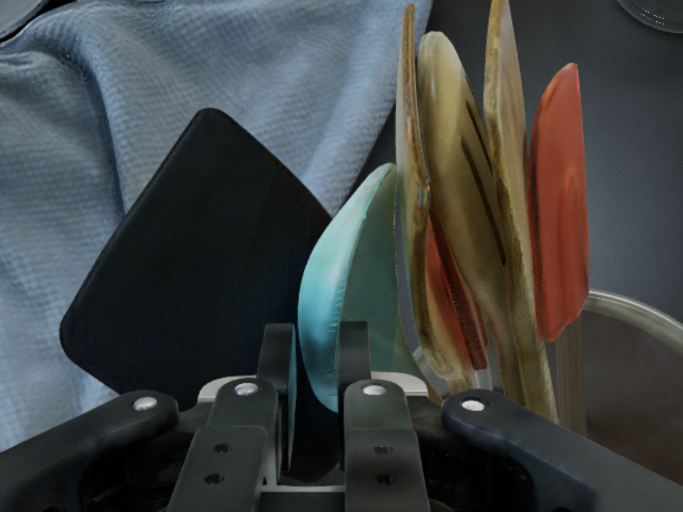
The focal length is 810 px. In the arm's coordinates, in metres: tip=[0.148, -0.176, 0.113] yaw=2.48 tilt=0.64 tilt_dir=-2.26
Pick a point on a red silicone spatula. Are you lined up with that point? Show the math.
Red silicone spatula: at (559, 239)
Going straight down, the gripper lands at: (319, 386)
Gap right in the image ≈ 0.080 m
Gap up in the image ≈ 0.053 m
Image right, in the arm's axes = (cos(yaw), sin(yaw)) = (cos(2.48), sin(2.48)) = (-0.789, 0.614)
Image up, in the arm's axes = (-sin(yaw), cos(yaw)) = (-0.614, -0.789)
Move = gap right × image right + gap up × image up = 0.080 × (-0.789, 0.614) + 0.053 × (-0.614, -0.789) = (-0.096, 0.007) m
New position = tip + move = (0.148, -0.176) + (-0.096, 0.007) = (0.052, -0.169) m
Length of the move = √((-0.096)² + 0.007²) = 0.096 m
Lined up (within 0.02 m)? 0.096 ≥ 0.02, so no
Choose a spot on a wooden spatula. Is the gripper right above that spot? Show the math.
Wooden spatula: at (510, 105)
Going straight down, the gripper lands at: (319, 386)
Gap right in the image ≈ 0.052 m
Gap up in the image ≈ 0.071 m
Image right, in the arm's axes = (cos(yaw), sin(yaw)) = (cos(2.48), sin(2.48)) = (-0.789, 0.614)
Image up, in the arm's axes = (-sin(yaw), cos(yaw)) = (-0.614, -0.789)
Move = gap right × image right + gap up × image up = 0.052 × (-0.789, 0.614) + 0.071 × (-0.614, -0.789) = (-0.085, -0.024) m
New position = tip + move = (0.148, -0.176) + (-0.085, -0.024) = (0.063, -0.200) m
Length of the move = √((-0.085)² + (-0.024)²) = 0.088 m
Lined up (within 0.02 m)? 0.088 ≥ 0.02, so no
